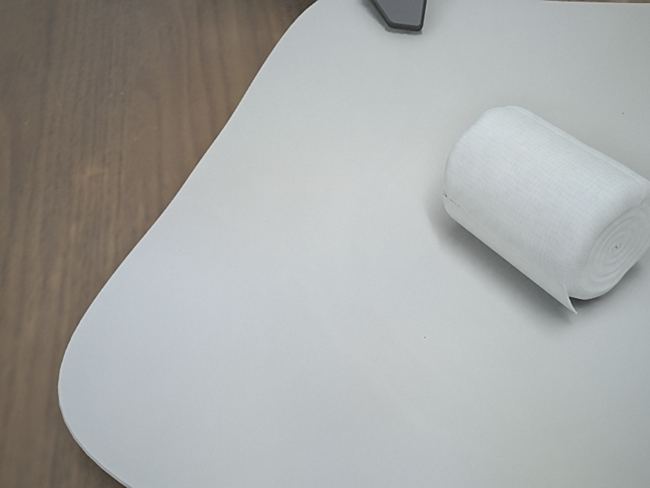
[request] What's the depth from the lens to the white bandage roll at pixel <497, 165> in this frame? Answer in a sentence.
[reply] Seen from the camera, the white bandage roll at pixel <497, 165> lies at a depth of 0.183 m.
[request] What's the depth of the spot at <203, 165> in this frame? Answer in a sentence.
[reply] Seen from the camera, the spot at <203, 165> lies at a depth of 0.236 m.
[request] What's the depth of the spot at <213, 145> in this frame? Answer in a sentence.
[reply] Seen from the camera, the spot at <213, 145> lies at a depth of 0.241 m.
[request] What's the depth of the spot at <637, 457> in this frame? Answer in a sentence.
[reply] Seen from the camera, the spot at <637, 457> lies at a depth of 0.155 m.
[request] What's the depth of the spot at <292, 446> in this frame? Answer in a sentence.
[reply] Seen from the camera, the spot at <292, 446> lies at a depth of 0.169 m.
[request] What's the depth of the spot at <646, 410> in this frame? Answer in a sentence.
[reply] Seen from the camera, the spot at <646, 410> lies at a depth of 0.164 m.
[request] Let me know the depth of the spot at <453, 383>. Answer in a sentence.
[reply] The spot at <453, 383> lies at roughly 0.179 m from the camera.
